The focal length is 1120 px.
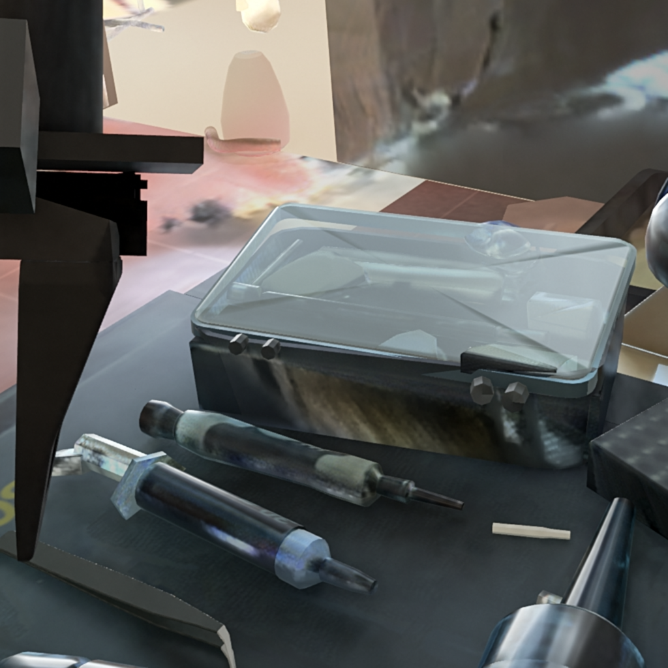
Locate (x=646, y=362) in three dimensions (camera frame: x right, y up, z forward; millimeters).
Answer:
(271, -25, 970)

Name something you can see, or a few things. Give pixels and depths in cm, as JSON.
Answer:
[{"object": "precision screwdriver", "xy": [229, 450], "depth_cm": 41.4}, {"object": "thermal paste syringe", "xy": [310, 565], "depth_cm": 35.4}]

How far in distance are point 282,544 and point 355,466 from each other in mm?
47

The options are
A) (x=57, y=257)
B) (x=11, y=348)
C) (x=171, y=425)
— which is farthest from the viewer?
(x=11, y=348)

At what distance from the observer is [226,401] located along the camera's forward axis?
44.5 centimetres

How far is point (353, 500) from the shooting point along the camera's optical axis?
0.393 metres

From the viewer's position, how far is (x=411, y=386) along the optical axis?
1.341 feet

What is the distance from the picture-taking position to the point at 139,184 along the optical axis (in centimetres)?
29.1

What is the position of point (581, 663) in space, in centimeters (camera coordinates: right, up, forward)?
(6.0, -7.9, 27.0)

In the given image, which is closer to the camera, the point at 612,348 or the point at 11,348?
the point at 612,348

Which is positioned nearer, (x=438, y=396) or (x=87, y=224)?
(x=87, y=224)

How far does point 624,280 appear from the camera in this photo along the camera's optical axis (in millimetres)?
426

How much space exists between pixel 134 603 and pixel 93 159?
169 mm

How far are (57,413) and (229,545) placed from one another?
5.18 inches

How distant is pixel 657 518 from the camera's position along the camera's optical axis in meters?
0.371

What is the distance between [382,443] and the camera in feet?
1.405

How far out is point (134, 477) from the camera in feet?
1.285

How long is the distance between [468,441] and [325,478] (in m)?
0.057
